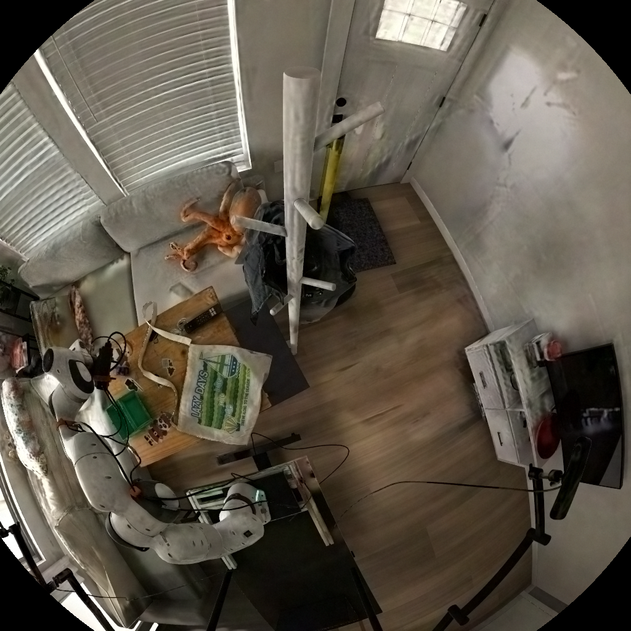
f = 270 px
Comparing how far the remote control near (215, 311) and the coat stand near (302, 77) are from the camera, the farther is the remote control.
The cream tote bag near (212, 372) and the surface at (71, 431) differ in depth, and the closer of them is the surface at (71, 431).
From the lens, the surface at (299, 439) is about 1593 mm away.
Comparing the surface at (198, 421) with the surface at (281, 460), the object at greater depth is the surface at (281, 460).
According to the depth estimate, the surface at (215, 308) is 915 mm from the camera.
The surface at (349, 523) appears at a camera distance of 1569 mm.
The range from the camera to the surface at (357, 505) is 1613 mm.
